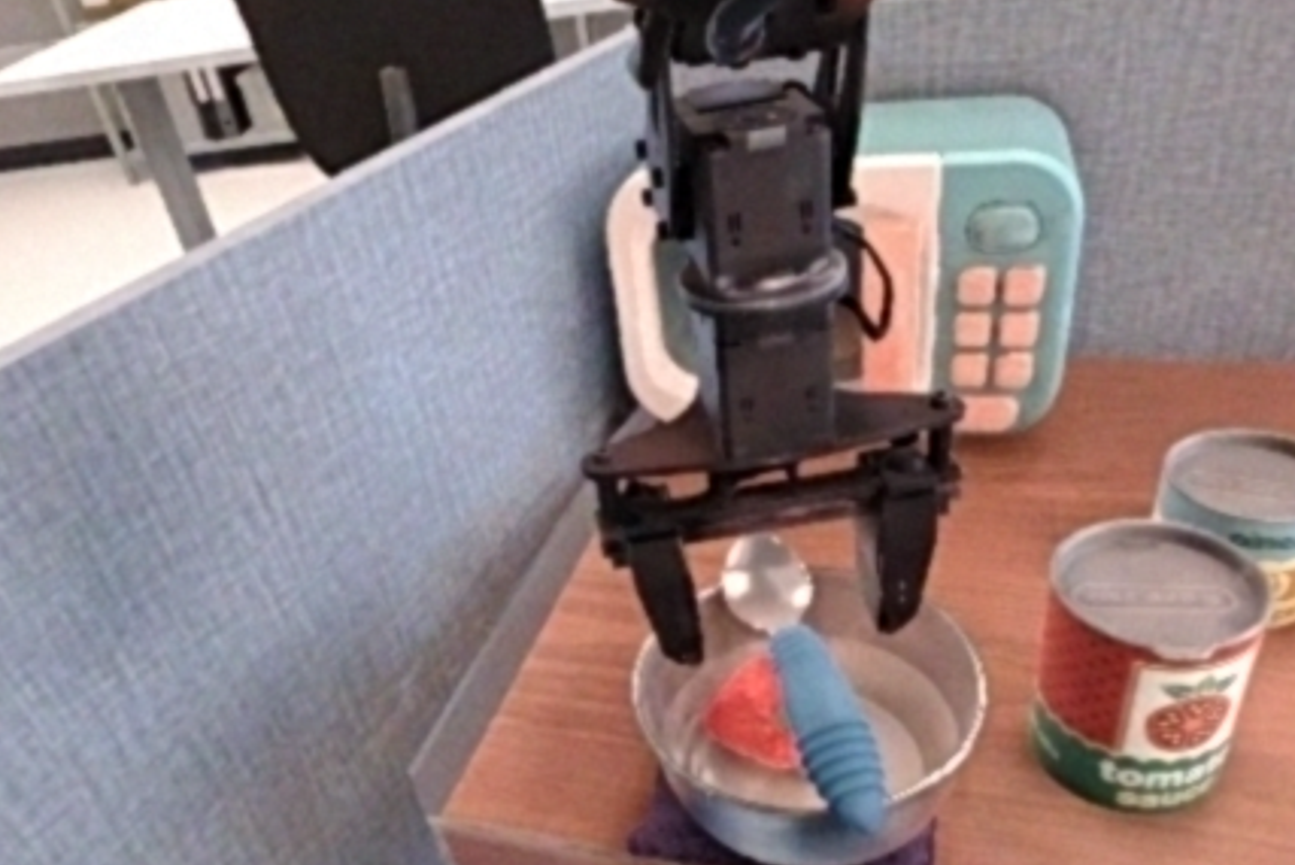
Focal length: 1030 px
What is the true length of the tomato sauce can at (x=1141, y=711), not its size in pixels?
roughly 103 mm

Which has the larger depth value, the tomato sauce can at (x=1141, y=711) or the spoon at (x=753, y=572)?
the spoon

